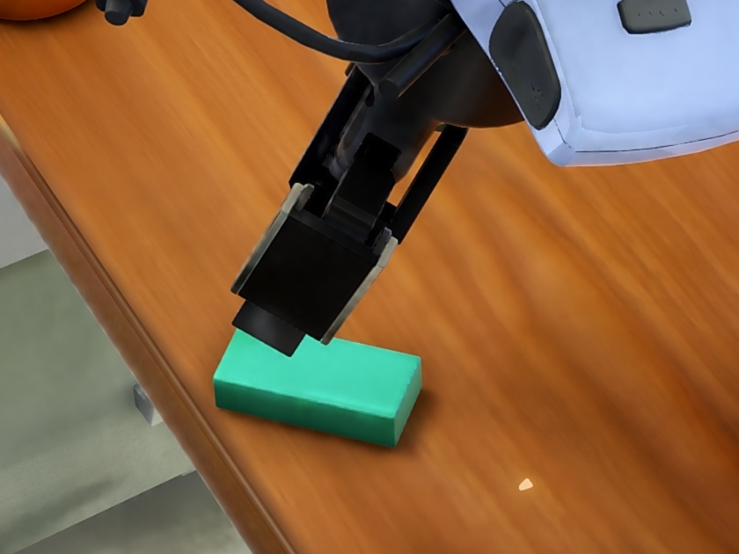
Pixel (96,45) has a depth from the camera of 130.2 cm.
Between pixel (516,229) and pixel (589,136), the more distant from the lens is pixel (516,229).
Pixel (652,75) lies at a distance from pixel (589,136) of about 2.5 cm.
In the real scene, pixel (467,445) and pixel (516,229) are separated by 9.7 cm, point to point.
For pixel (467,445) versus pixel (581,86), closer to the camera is pixel (581,86).
